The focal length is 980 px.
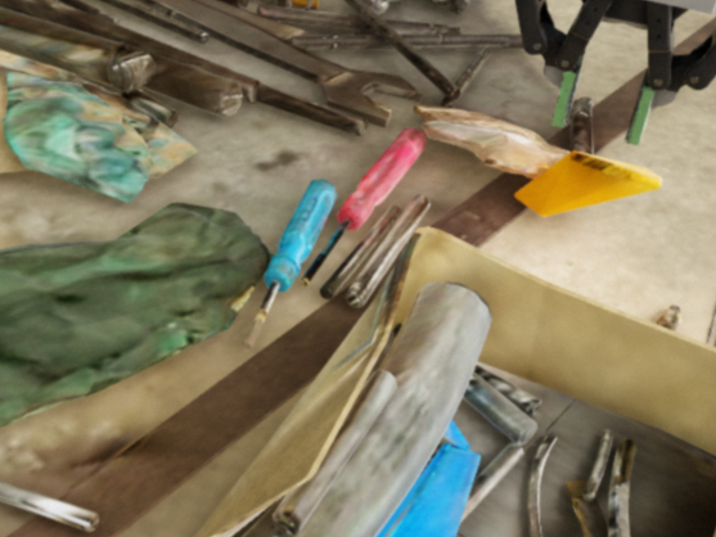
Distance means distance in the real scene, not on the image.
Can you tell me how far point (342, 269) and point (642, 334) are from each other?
205 millimetres

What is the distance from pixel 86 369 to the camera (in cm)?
57.1

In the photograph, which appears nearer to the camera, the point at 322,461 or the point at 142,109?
the point at 322,461

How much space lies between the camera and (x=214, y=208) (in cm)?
69.9

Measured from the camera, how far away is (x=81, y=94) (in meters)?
0.771

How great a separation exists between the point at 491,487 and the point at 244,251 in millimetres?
239

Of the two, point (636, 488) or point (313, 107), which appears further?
point (313, 107)

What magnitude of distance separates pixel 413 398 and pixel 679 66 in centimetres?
24.7

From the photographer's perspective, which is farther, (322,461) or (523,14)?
(523,14)

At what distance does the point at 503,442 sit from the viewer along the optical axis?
1.787 feet

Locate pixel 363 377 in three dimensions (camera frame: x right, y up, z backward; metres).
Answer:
(0.002, -0.053, -0.480)

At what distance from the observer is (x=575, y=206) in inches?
27.65

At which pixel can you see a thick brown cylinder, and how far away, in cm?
[134,61], 79.7 cm

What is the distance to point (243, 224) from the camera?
2.247 feet

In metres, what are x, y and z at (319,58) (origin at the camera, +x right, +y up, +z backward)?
(-0.035, 0.191, -0.888)

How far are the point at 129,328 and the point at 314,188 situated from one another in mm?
185

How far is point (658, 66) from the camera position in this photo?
0.559 meters

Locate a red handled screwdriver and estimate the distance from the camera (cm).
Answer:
(386, 172), 73.2 cm

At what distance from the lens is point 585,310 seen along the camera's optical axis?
1.829 ft
